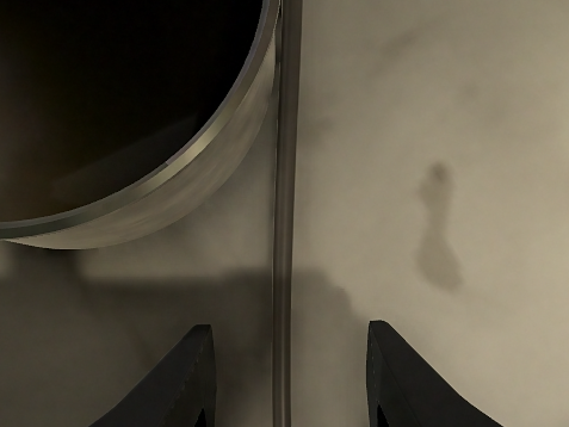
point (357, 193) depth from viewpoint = 0.132 m.
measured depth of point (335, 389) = 0.125 m.
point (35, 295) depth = 0.130 m.
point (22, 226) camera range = 0.092 m.
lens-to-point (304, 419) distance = 0.124 m.
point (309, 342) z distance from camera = 0.127 m.
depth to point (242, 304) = 0.129 m.
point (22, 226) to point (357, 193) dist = 0.066 m.
